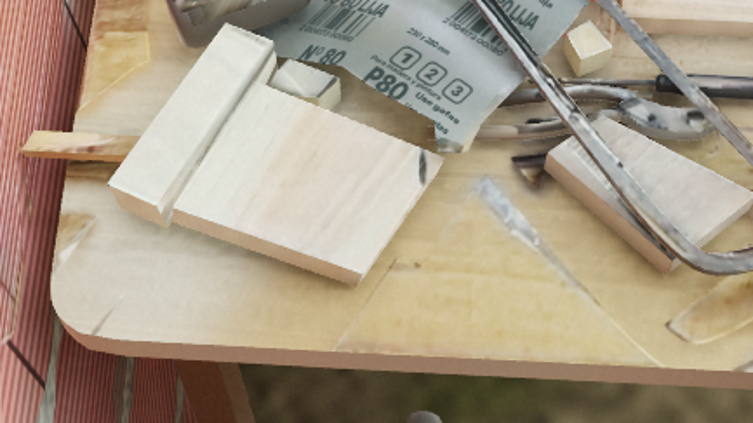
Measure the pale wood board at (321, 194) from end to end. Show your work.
True size ≈ 14.5 cm
Opposite edges: (210, 150), (399, 226)
Apparent size = sqrt((399 - 210)^2 + (226 - 150)^2) = 204 px
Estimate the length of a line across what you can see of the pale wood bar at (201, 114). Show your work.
True size ≈ 16.0 cm
Opposite edges: (132, 213), (258, 35)
Apparent size = sqrt((258 - 132)^2 + (213 - 35)^2) = 218 px
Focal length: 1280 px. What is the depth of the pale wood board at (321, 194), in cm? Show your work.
Distance from the camera = focal length * true size / apparent size = 1280 * 14.5 / 204 = 91.0 cm
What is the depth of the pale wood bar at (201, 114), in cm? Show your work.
Distance from the camera = focal length * true size / apparent size = 1280 * 16.0 / 218 = 93.9 cm
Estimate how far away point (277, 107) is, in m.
0.93
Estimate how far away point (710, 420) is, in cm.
159.4
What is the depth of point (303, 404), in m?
1.67
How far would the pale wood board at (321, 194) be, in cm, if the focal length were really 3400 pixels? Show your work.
Distance from the camera = focal length * true size / apparent size = 3400 * 14.5 / 204 = 241.7 cm
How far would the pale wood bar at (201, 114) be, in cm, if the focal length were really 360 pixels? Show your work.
Distance from the camera = focal length * true size / apparent size = 360 * 16.0 / 218 = 26.4 cm
